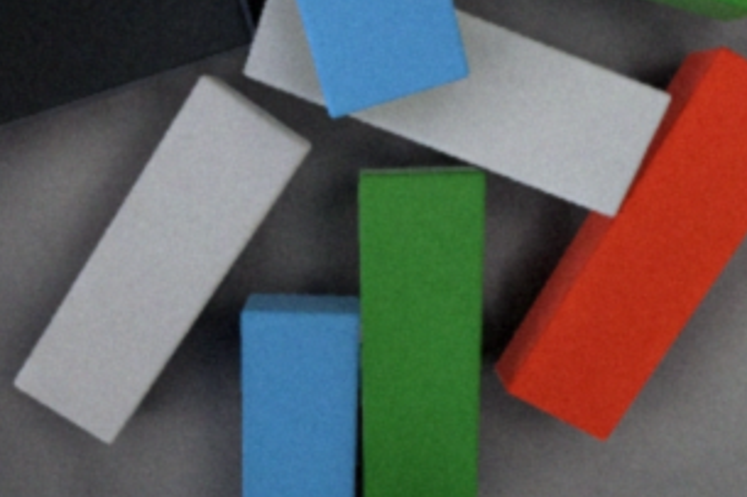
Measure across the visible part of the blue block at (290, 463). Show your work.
Real size ~ 1.6 cm
Opposite edges: (242, 463), (354, 463)
Apparent size = 354 - 242 = 112 px
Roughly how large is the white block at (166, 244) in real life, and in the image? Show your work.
Real size ~ 5.1 cm
Opposite edges: (56, 411), (259, 106)
Apparent size = sqrt((259 - 56)**2 + (411 - 106)**2) = 366 px
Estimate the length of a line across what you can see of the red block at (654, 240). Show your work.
Real size ~ 1.6 cm
Opposite edges: (615, 214), (714, 280)
Apparent size = sqrt((714 - 615)**2 + (280 - 214)**2) = 119 px
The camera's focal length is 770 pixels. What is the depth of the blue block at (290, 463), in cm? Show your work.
Distance from the camera = focal length * real size / apparent size = 770 * 1.6 / 112 = 11.0 cm
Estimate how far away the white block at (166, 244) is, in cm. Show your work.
Distance from the camera = focal length * real size / apparent size = 770 * 5.1 / 366 = 10.7 cm
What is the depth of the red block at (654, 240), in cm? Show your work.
Distance from the camera = focal length * real size / apparent size = 770 * 1.6 / 119 = 10.4 cm
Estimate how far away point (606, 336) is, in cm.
10.4
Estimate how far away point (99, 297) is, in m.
0.105
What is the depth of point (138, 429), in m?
0.121
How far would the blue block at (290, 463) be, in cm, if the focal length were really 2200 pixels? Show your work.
Distance from the camera = focal length * real size / apparent size = 2200 * 1.6 / 112 = 31.4 cm
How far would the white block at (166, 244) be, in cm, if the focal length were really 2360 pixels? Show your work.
Distance from the camera = focal length * real size / apparent size = 2360 * 5.1 / 366 = 32.9 cm
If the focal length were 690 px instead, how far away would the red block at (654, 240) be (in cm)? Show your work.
Distance from the camera = focal length * real size / apparent size = 690 * 1.6 / 119 = 9.3 cm
